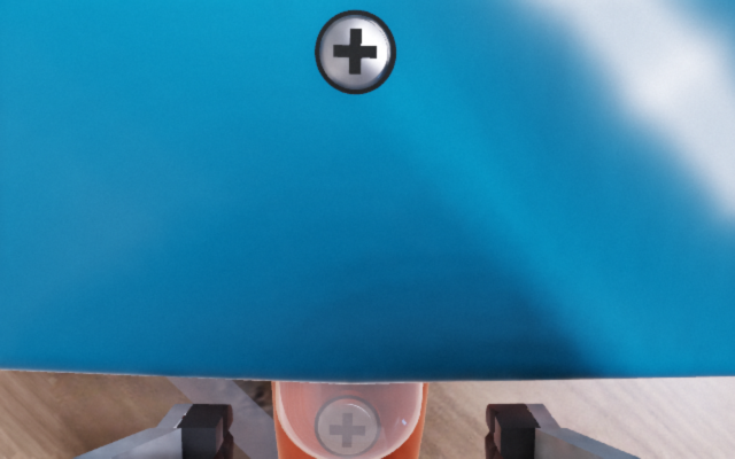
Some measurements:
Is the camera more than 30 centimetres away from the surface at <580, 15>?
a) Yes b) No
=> b
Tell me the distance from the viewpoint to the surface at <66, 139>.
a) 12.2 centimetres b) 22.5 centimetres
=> a
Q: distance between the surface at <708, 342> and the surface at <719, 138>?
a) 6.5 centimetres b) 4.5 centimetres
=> b
